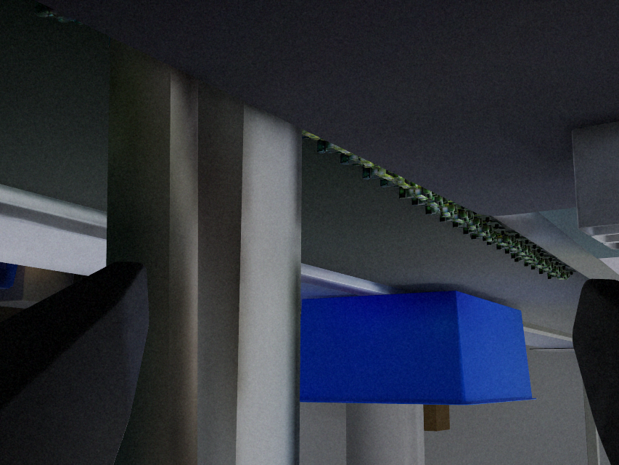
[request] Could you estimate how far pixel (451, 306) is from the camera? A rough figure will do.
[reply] 153 cm
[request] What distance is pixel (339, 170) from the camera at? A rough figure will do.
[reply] 72 cm
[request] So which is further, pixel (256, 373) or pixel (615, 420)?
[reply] Pixel (256, 373)
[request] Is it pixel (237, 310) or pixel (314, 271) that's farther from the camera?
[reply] Pixel (314, 271)
